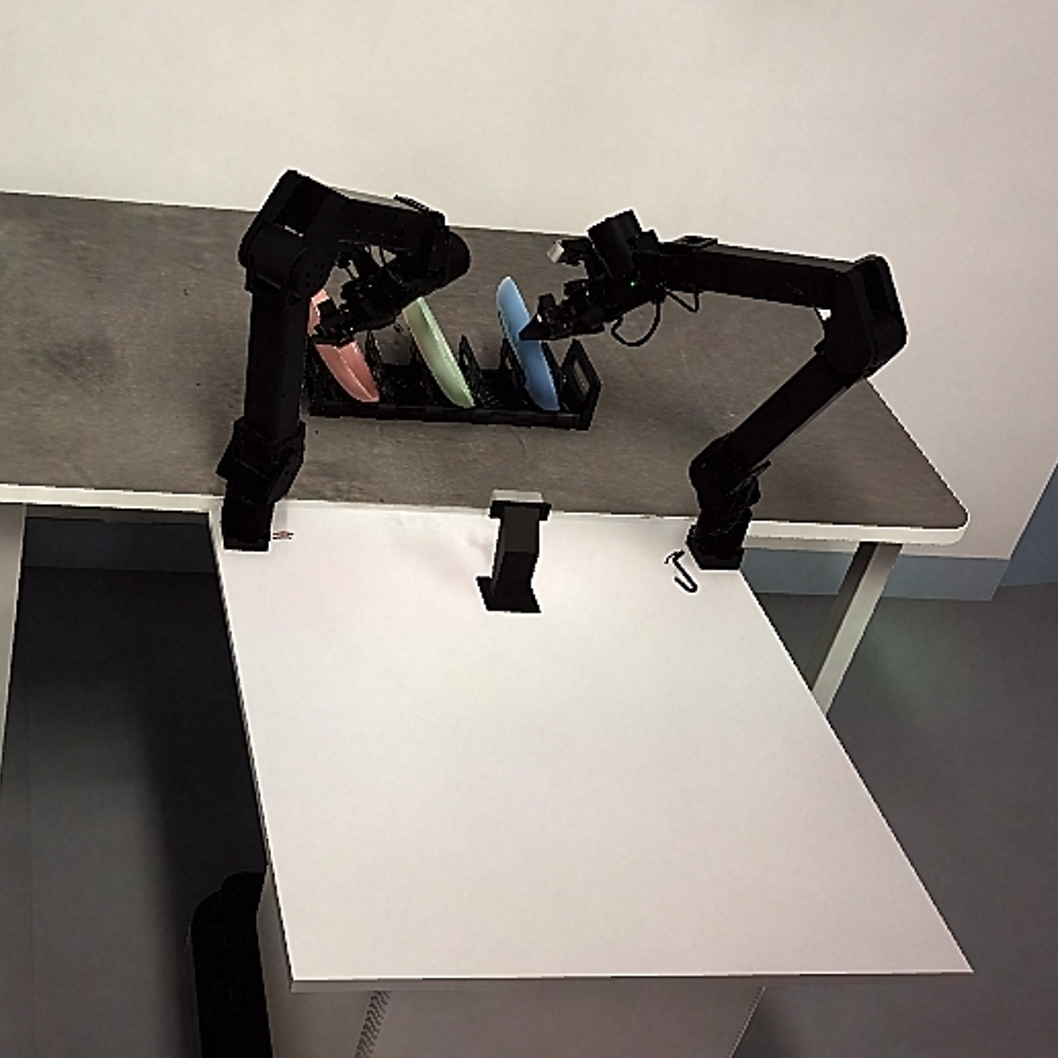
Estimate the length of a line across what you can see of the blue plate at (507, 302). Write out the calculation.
Physical span ~ 18.4 cm
Edge pixels: (500, 283), (549, 410)
Span in pixels = sqrt((549 - 500)**2 + (410 - 283)**2) = 136 px
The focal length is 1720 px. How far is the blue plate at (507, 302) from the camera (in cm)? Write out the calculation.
Distance = focal length * physical span / span in pixels = 1720 * 18.4 / 136 = 232.7 cm
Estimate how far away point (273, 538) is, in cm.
205.1
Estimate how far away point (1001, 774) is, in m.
3.075
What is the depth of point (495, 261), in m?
2.763
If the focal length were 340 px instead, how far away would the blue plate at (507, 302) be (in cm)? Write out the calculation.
Distance = focal length * physical span / span in pixels = 340 * 18.4 / 136 = 46.0 cm
